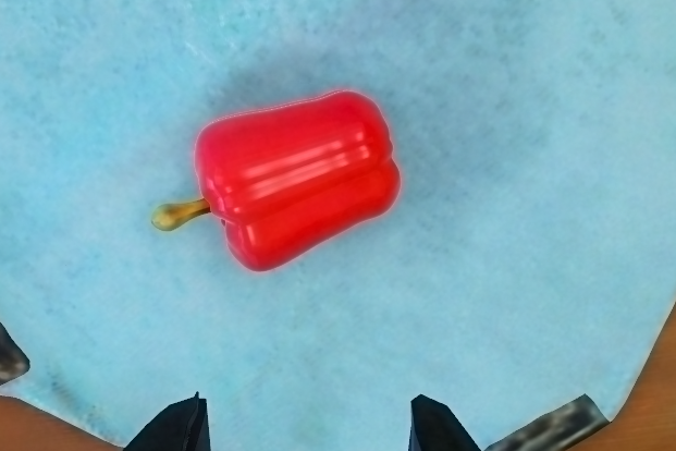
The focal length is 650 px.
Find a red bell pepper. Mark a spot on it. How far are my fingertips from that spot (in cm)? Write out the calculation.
Where the fingertips would meet: at (308, 435), depth ≈ 17.4 cm
Red bell pepper: at (287, 166), depth ≈ 17.9 cm
Ahead = object depth − fingertip depth = 17.9 − 17.4 = 0.5 cm
Right of the fingertips ≈ -0.6 cm
Down from the fingertips ≈ -7.3 cm
Distance = √(ahead² + right² + down²) = √(0.5² + (-0.6)² + (-7.3)²) = 7.3 cm
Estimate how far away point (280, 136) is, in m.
0.18
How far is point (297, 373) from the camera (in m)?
0.25
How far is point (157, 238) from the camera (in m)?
0.23
